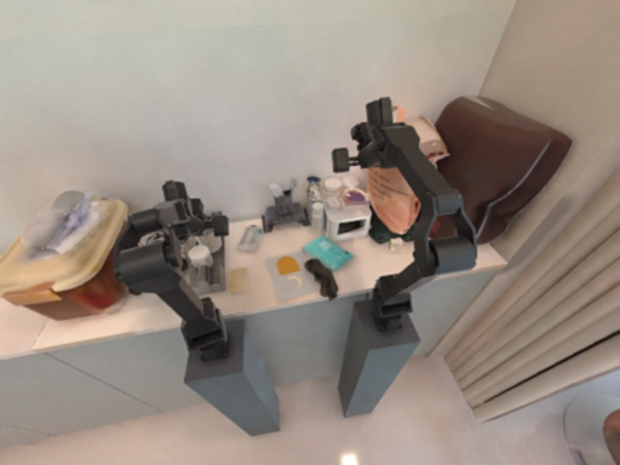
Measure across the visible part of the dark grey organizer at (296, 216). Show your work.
Physical span: about 14.8 cm
Edges: (264, 213), (302, 207)
Span in pixels = sqrt((302 - 264)^2 + (213 - 207)^2) = 38 px
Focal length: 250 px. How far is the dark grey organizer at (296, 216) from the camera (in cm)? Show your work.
Distance from the camera = focal length * physical span / span in pixels = 250 * 14.8 / 38 = 97.4 cm
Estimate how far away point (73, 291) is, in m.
0.63
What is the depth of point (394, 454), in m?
1.17
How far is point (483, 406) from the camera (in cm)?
117.5
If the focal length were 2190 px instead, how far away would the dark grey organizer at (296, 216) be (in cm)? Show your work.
Distance from the camera = focal length * physical span / span in pixels = 2190 * 14.8 / 38 = 852.9 cm
